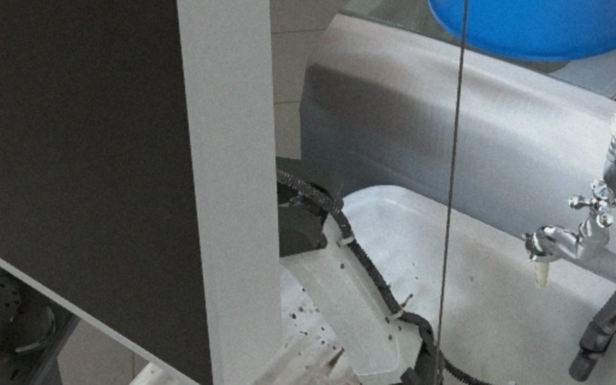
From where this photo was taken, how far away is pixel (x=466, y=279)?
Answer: around 1.49 m
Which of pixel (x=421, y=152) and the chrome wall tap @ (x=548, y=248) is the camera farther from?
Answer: pixel (x=421, y=152)
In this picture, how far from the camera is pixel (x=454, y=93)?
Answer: around 1.50 m
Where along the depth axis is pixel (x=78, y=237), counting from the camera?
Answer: around 0.68 m
